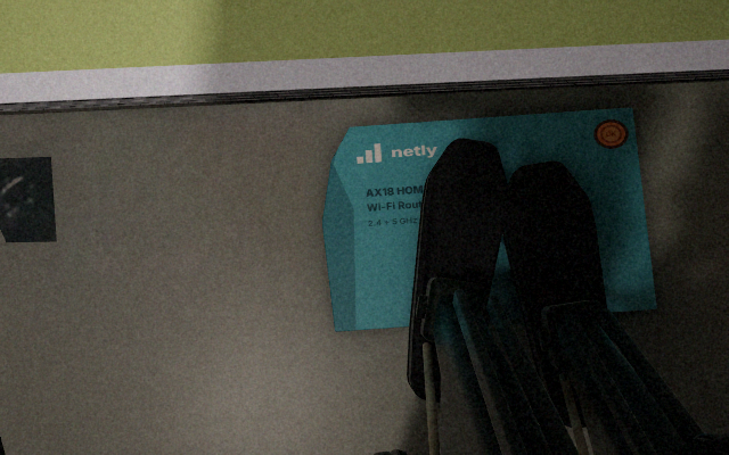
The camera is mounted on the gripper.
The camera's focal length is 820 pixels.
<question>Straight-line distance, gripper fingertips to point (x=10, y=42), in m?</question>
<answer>0.106 metres</answer>
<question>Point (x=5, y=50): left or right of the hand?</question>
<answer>left</answer>
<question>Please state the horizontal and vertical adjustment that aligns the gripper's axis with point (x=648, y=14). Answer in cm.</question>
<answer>right by 4.9 centimetres, then up by 1.9 centimetres</answer>
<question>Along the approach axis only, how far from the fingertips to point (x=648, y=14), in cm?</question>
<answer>8.6 centimetres</answer>
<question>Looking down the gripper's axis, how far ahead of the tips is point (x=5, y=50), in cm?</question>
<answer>8.2 centimetres</answer>
